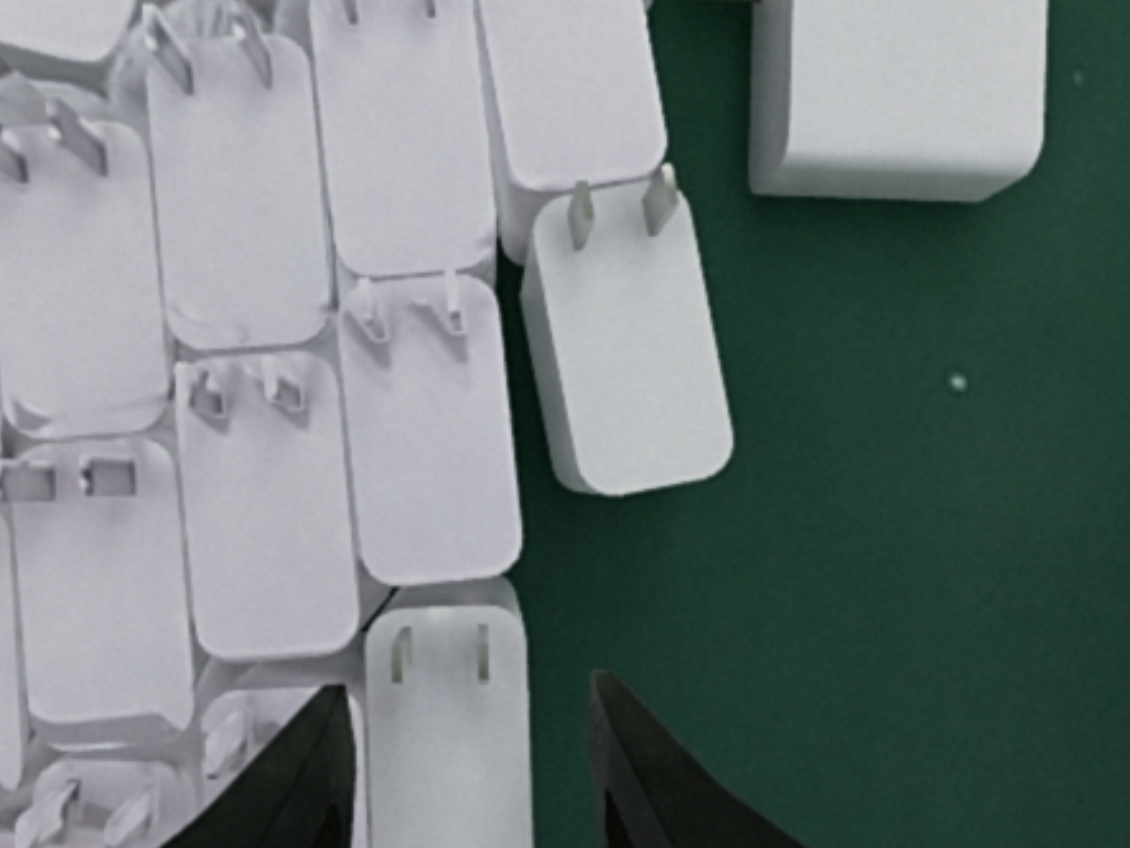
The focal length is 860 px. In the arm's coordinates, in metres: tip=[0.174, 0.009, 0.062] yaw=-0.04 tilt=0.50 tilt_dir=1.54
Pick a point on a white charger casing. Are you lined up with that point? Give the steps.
White charger casing: at (441, 800)
Where the gripper would land: (474, 667)
Gap right in the picture ≈ -0.006 m
Gap up in the picture ≈ -0.022 m
Picture right, in the arm's axes = (cos(yaw), sin(yaw)) = (cos(-0.04), sin(-0.04)) = (0.999, -0.040)
Picture up, in the arm's axes = (-sin(yaw), cos(yaw)) = (0.040, 0.999)
Move = gap right × picture right + gap up × picture up = -0.006 × (0.999, -0.040) + (-0.022) × (0.040, 0.999) = (-0.007, -0.022) m
Goal = tip + move = (0.174, 0.009) + (-0.007, -0.022) = (0.167, -0.013) m
Distance to move = √((-0.007)² + (-0.022)²) = 0.023 m
Lined up (within 0.02 m)? 0.023 ≥ 0.02, so no
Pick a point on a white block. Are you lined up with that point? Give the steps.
White block: at (92, 625)
Where the gripper would land: (474, 667)
Gap right in the picture ≈ -0.061 m
Gap up in the picture ≈ 0.010 m
Picture right, in the arm's axes = (cos(yaw), sin(yaw)) = (cos(-0.04), sin(-0.04)) = (0.999, -0.040)
Picture up, in the arm's axes = (-sin(yaw), cos(yaw)) = (0.040, 0.999)
Move = gap right × picture right + gap up × picture up = -0.061 × (0.999, -0.040) + 0.010 × (0.040, 0.999) = (-0.061, 0.012) m
Goal = tip + move = (0.174, 0.009) + (-0.061, 0.012) = (0.113, 0.021) m
Distance to move = √((-0.061)² + 0.012²) = 0.062 m
Lined up (within 0.02 m)? 0.062 ≥ 0.02, so no
